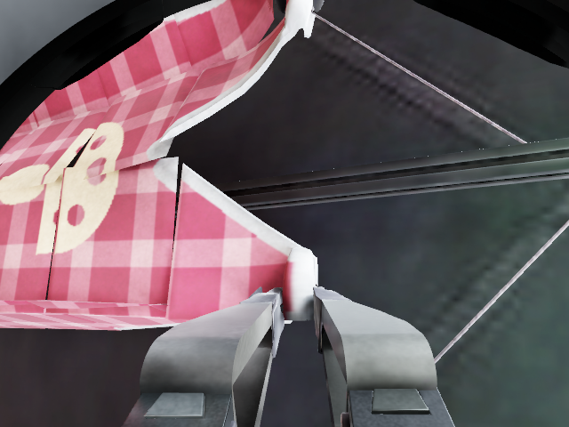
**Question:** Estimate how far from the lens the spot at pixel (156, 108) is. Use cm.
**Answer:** 21.3

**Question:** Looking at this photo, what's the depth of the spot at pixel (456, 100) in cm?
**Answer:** 23.2

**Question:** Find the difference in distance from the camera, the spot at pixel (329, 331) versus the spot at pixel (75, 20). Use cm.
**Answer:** 8.5

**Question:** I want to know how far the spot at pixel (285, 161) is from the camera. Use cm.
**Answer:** 28.5

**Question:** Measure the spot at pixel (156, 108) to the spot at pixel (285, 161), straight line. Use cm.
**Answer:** 11.1

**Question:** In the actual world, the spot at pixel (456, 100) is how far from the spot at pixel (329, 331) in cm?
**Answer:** 21.1

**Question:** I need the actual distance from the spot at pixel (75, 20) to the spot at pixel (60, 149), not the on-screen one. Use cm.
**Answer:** 26.2

